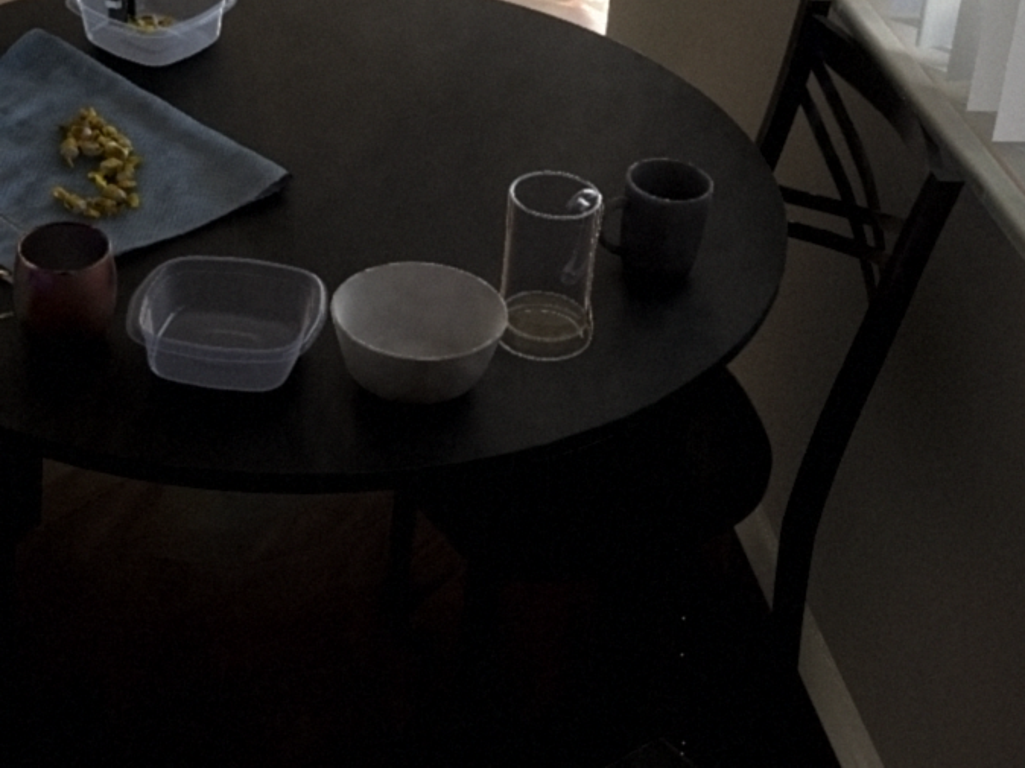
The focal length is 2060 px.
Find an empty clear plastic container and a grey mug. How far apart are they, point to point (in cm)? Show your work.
Empty clear plastic container: pixel (260, 342), depth ~ 192.6 cm
Grey mug: pixel (663, 242), depth ~ 204.5 cm
Difference across the image ~ 39.1 cm
Depth difference = 204.5 - 192.6 = 11.9 cm
Straight-line distance = sqrt(difference across the image**2 + depth difference**2) = sqrt(39.1**2 + 11.9**2) = 40.9 cm
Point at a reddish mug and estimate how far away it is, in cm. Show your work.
Location: (69, 266)
Edges: (64, 222), (64, 355)
Apparent size = 355 - 222 = 133 px
Real size ~ 12.3 cm
Depth = focal length * real size / apparent size = 2060 * 12.3 / 133 = 190.5 cm
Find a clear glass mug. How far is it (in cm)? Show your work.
Location: (546, 330)
Edges: (541, 360), (558, 172)
Apparent size = sqrt((558 - 541)**2 + (360 - 172)**2) = 189 px
Real size ~ 17.8 cm
Depth = focal length * real size / apparent size = 2060 * 17.8 / 189 = 194.0 cm
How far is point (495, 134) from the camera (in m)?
2.33
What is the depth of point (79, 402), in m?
1.82
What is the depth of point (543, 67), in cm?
249.0
